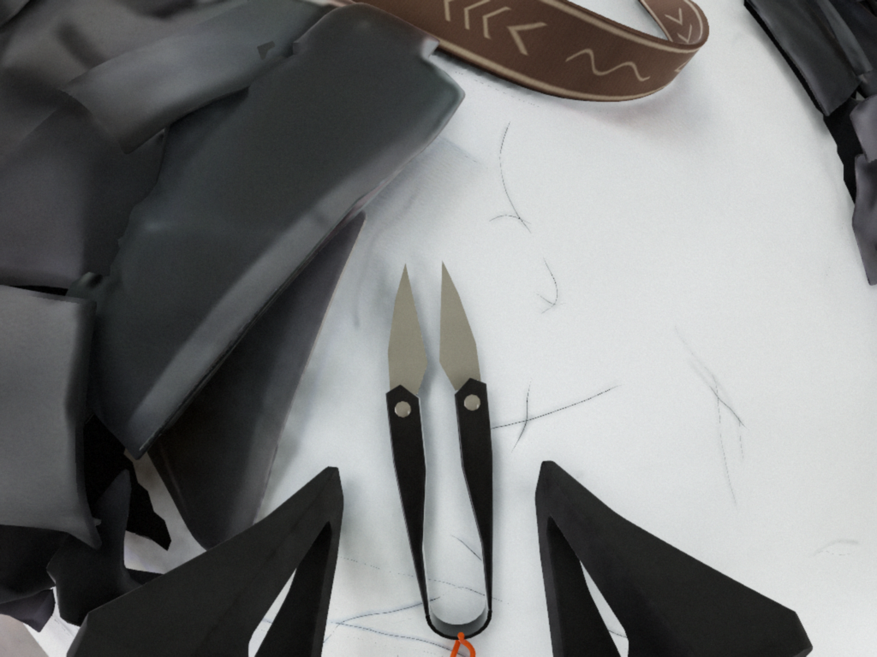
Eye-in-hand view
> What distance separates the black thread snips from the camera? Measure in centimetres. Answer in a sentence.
The picture puts the black thread snips at a depth of 11 cm.
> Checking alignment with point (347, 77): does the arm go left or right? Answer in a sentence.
The side of the gripper that point (347, 77) is on is the left.
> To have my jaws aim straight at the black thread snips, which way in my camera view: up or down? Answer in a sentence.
Aiming the end effector at the black thread snips requires, in the camera image, a move up.
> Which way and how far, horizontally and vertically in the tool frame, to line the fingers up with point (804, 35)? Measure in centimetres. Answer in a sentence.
The alignment correction needed for point (804, 35) in the tool frame is 18 cm right and 16 cm up.
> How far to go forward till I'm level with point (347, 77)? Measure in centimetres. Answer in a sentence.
To be level with point (347, 77), the gripper must still advance 5 cm.
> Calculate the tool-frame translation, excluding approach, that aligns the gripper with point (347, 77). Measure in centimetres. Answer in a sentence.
The sideways and vertical offset from the gripper's axis to point (347, 77) is 3 cm left and 10 cm up.
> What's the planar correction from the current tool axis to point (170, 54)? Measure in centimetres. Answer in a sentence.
The sideways and vertical offset from the gripper's axis to point (170, 54) is 7 cm left and 12 cm up.
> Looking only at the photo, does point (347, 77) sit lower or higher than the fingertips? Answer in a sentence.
In the photo, point (347, 77) appears higher than the fingertips.
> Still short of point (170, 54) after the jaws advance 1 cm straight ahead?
Yes
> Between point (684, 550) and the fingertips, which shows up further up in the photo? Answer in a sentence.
The fingertips are further up in the photo.
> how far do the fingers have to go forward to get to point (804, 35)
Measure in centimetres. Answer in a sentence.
The fingertips would come level with point (804, 35) after a forward move of 9 cm.
